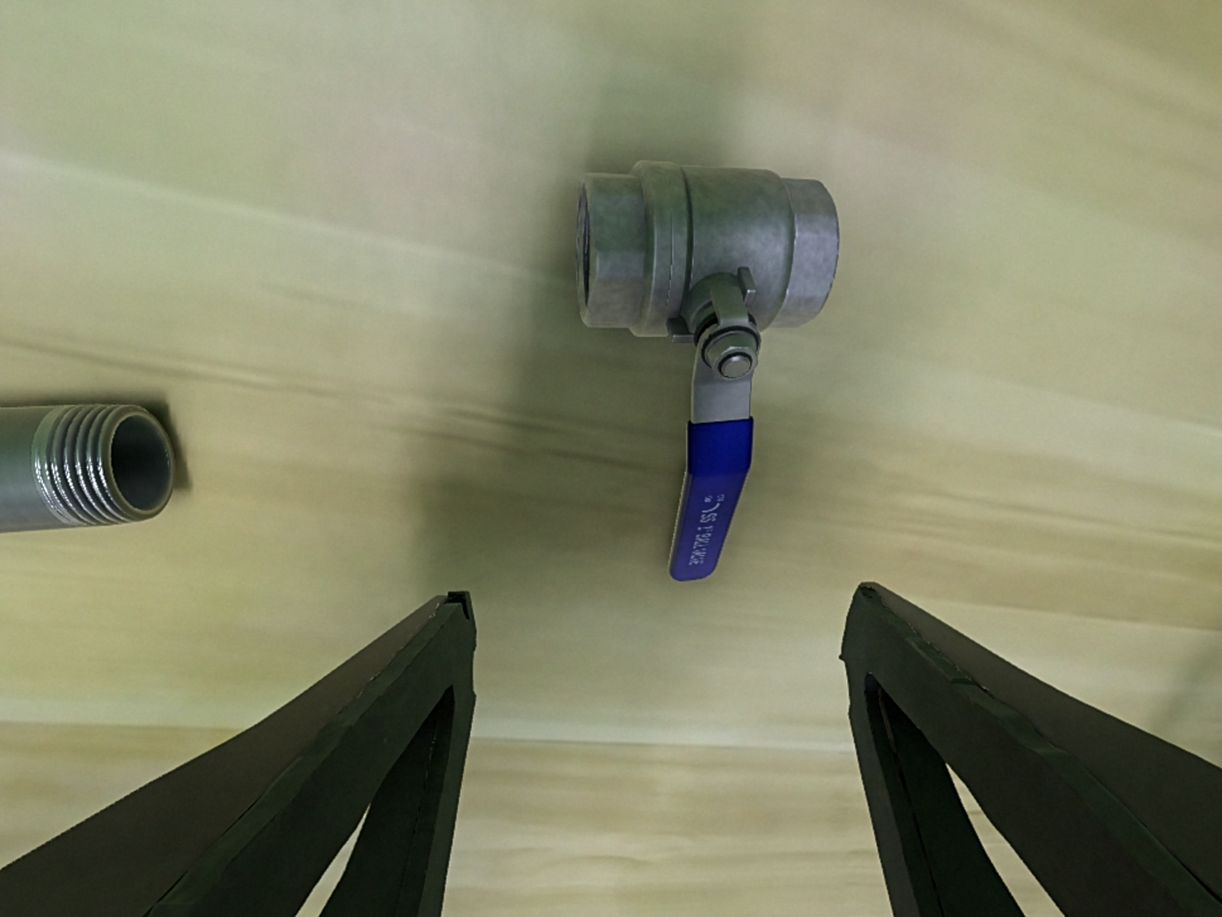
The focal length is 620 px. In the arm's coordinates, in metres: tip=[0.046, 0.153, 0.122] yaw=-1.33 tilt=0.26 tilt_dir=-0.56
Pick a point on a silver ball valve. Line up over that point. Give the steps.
Silver ball valve: at (713, 233)
Spot straight below the gripper: (583, 423)
Gap right in the picture: about 0.028 m
Gap up in the picture: about 0.056 m
Picture right, in the arm's axes = (cos(yaw), sin(yaw)) = (cos(-1.33), sin(-1.33)) = (0.238, -0.971)
Picture up, in the arm's axes = (-sin(yaw), cos(yaw)) = (0.971, 0.238)
Move = gap right * picture right + gap up * picture up = 0.028 * (0.238, -0.971) + 0.056 * (0.971, 0.238) = (0.061, -0.014) m
Goal = tip + move = (0.046, 0.153) + (0.061, -0.014) = (0.107, 0.139) m
Distance to move = sqrt(0.061^2 + (-0.014)^2) = 0.063 m
Lined up to begin with (within 0.02 m)? 0.063 >= 0.02, so no
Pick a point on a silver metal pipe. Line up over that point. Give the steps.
Silver metal pipe: at (54, 462)
Spot straight below the gripper: (583, 423)
Gap right in the picture: about -0.129 m
Gap up in the picture: about 0.008 m (measured parallel to the ground, though from here the point appears below the landing spot)
Picture right, in the arm's axes = (cos(yaw), sin(yaw)) = (cos(-1.33), sin(-1.33)) = (0.238, -0.971)
Picture up, in the arm's axes = (-sin(yaw), cos(yaw)) = (0.971, 0.238)
Move = gap right * picture right + gap up * picture up = -0.129 * (0.238, -0.971) + 0.008 * (0.971, 0.238) = (-0.023, 0.127) m
Goal = tip + move = (0.046, 0.153) + (-0.023, 0.127) = (0.023, 0.280) m
Distance to move = sqrt((-0.023)^2 + 0.127^2) = 0.129 m
Lined up to begin with (within 0.02 m)? 0.129 >= 0.02, so no
